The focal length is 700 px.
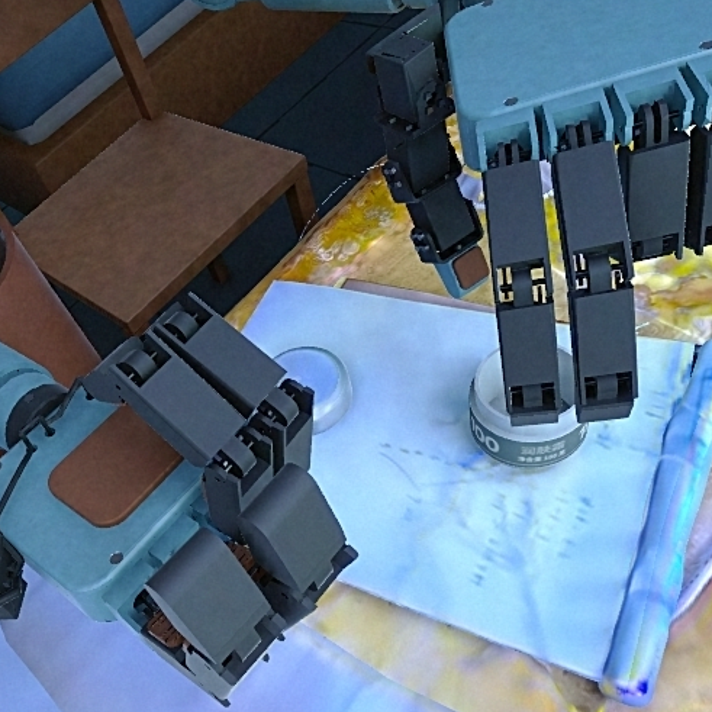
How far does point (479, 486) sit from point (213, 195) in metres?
0.90

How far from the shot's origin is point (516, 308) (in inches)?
11.51

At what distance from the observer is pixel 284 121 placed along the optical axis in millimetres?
2113

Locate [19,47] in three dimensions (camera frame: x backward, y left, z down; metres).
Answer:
(-1.122, 0.558, -0.503)

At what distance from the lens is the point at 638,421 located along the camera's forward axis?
1.408 ft

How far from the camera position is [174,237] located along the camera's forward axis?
1134mm

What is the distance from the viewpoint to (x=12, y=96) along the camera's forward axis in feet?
5.27

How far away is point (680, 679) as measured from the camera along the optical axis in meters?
0.34

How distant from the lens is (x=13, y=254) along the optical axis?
50.5 cm

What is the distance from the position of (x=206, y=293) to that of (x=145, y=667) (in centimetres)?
139.1

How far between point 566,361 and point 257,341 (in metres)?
0.21

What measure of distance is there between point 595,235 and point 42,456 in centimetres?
23.8

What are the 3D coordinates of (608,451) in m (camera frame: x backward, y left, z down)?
(-0.423, -0.135, 0.057)

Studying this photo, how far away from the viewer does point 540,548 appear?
1.287 feet

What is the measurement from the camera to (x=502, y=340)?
29.8 centimetres

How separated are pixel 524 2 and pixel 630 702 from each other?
0.32m

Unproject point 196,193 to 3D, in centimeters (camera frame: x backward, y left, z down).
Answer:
(-119.7, 28.2, -27.2)

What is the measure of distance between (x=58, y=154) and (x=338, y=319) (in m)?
1.52
